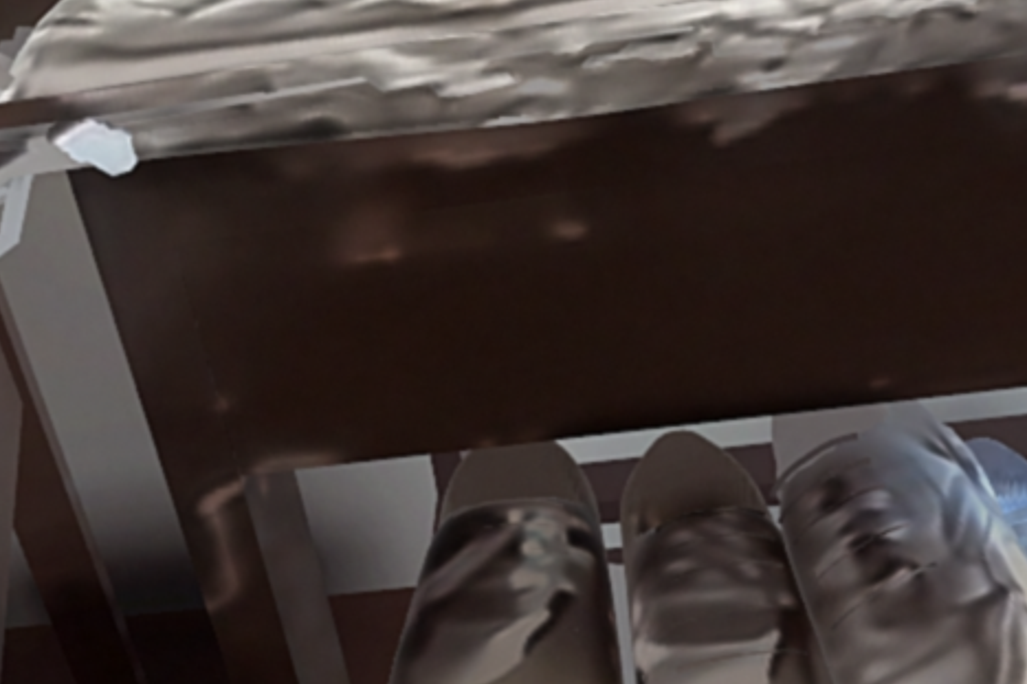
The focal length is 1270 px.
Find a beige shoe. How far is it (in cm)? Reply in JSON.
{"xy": [498, 676], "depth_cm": 52.7}
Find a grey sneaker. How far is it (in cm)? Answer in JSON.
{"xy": [918, 597], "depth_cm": 47.1}
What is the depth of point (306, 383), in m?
0.297
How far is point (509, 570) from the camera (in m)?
0.551
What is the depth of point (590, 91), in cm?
23.7
